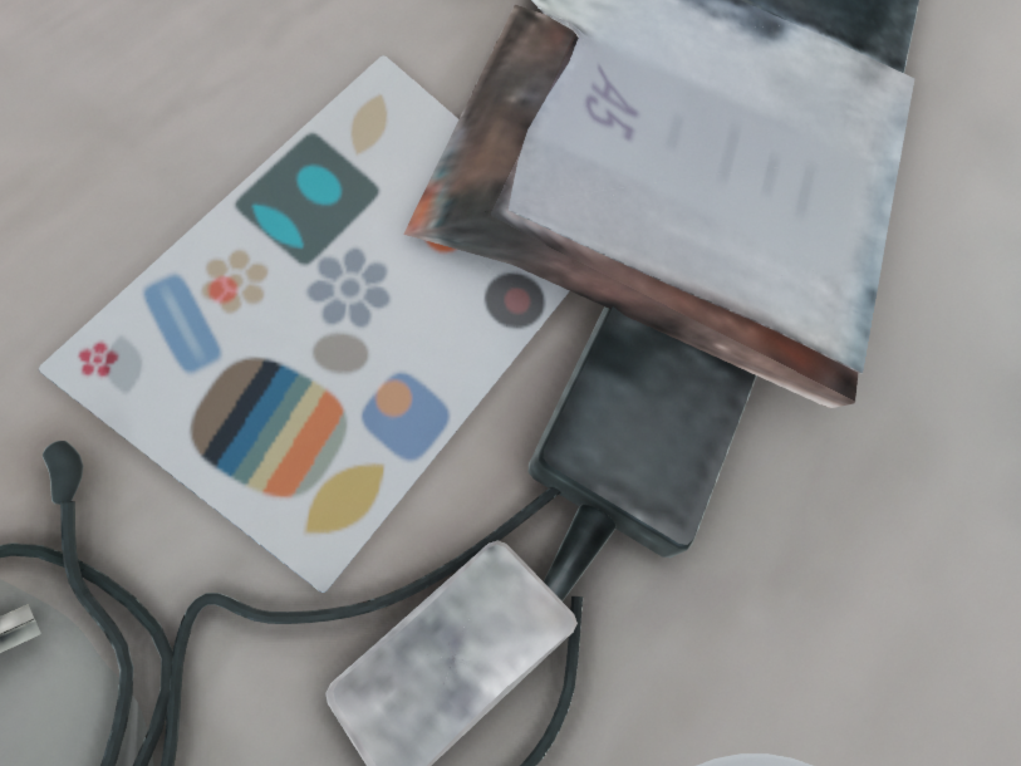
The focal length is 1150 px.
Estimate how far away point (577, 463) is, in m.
0.471
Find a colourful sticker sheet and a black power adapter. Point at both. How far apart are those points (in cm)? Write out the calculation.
Colourful sticker sheet: pixel (359, 377), depth ≈ 48.6 cm
Black power adapter: pixel (662, 407), depth ≈ 48.7 cm
Gap in the image plane ≈ 12.9 cm
Depth gap = 48.7 - 48.6 = 0.1 cm
Straight-line distance = √(gap in the image plane² + depth gap²) = √(12.9² + 0.1²) = 12.9 cm
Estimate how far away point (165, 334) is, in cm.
47.2
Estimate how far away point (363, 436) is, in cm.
47.8
